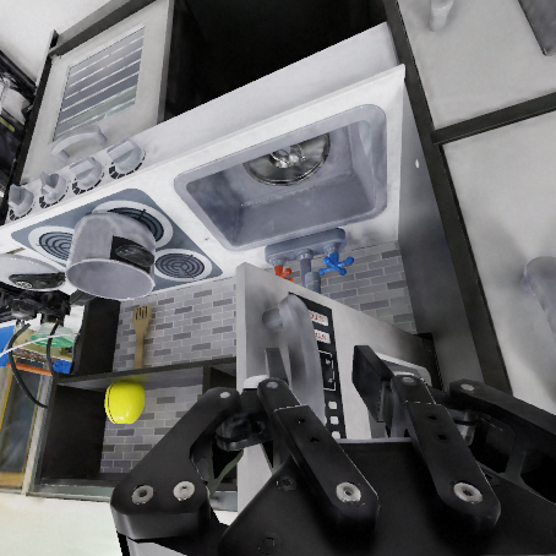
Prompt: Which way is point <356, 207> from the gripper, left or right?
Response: right

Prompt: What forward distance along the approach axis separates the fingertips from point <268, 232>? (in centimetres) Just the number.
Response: 39.3

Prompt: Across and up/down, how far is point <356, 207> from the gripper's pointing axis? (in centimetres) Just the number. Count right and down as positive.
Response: [12.2, -7.8]

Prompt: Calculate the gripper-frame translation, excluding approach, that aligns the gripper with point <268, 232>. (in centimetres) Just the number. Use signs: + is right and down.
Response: [-0.5, -4.0]

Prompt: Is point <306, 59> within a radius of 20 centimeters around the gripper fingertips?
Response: no

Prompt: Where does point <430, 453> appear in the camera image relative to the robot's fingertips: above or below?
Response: below

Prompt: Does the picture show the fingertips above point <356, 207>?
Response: no

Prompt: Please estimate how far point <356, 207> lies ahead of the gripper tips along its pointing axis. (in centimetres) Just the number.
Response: 35.7

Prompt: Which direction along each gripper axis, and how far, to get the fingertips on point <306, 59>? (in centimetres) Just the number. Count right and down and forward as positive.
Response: [2.8, -23.5, 29.6]

